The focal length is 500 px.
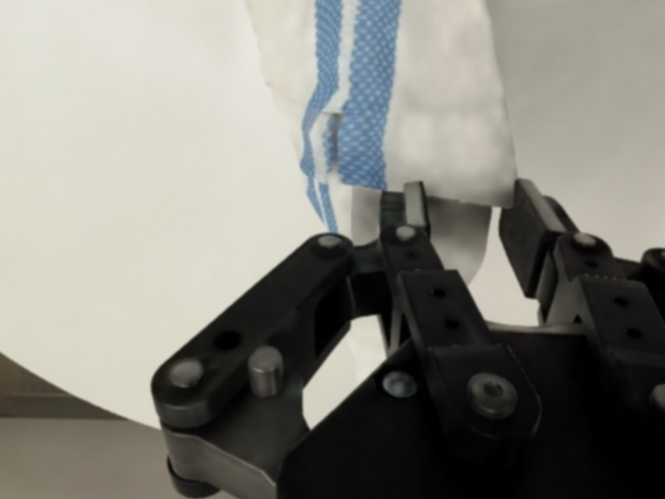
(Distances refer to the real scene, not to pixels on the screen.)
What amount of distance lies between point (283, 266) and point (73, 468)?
167.5 centimetres

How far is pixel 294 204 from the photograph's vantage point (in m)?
0.486

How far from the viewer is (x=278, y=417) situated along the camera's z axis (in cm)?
8.4

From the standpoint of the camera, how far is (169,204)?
0.494 metres

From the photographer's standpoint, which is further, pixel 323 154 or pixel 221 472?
pixel 323 154

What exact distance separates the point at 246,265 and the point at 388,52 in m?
0.409

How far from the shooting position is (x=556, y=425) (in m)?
0.076

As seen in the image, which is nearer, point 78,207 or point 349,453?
point 349,453

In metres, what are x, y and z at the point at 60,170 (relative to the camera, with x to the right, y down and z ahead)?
(-0.257, -0.075, 0.482)

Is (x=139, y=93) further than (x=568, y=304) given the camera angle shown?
Yes

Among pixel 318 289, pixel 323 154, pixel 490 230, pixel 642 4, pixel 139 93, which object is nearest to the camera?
pixel 318 289

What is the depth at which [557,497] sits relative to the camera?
0.218ft

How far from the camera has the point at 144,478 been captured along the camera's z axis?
1.446m

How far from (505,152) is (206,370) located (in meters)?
0.108

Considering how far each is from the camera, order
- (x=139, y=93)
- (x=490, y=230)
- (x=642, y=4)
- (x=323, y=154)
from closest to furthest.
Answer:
(x=323, y=154) < (x=642, y=4) < (x=139, y=93) < (x=490, y=230)

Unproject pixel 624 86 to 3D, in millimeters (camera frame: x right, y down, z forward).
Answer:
(244, -136, 410)

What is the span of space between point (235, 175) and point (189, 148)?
4.7 cm

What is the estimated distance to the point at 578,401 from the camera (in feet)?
0.264

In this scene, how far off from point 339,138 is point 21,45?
0.402 meters

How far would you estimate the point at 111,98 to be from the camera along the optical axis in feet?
1.450

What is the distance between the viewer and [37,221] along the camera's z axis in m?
0.513

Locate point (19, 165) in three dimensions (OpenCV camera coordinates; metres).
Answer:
(-0.295, -0.079, 0.481)

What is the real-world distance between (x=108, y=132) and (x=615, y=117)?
448 mm
